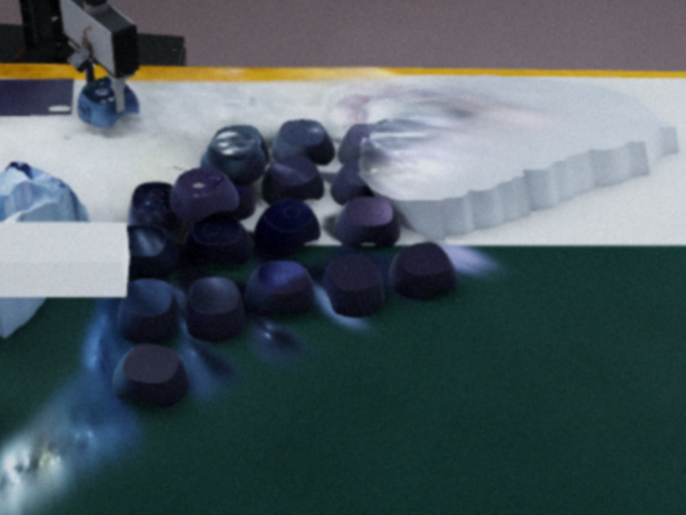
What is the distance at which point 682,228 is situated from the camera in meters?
2.093

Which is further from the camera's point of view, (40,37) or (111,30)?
(40,37)

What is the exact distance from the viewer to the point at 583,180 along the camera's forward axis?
2.127 metres

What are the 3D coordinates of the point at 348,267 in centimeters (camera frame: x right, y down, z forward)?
(0.8, 1.5, 193.3)

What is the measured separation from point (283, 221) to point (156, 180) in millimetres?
247

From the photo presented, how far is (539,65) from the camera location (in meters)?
3.658

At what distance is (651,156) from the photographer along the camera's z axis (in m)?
2.183

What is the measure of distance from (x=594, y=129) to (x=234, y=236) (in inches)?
24.97

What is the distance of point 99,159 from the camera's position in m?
2.140

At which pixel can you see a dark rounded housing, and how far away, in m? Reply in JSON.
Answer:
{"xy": [100, 94], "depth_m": 2.160}

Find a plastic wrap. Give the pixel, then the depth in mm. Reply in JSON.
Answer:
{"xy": [588, 137], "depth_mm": 2136}

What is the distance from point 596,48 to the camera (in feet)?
12.249

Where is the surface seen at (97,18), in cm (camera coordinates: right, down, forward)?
(-37.7, -36.8, 203.6)

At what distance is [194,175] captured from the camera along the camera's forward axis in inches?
78.81

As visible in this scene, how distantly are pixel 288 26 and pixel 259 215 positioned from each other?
5.801 ft

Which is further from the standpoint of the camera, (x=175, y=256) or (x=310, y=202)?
(x=310, y=202)

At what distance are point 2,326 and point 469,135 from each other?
786 mm

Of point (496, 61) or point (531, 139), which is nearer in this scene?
point (531, 139)

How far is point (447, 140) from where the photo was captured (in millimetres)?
2106
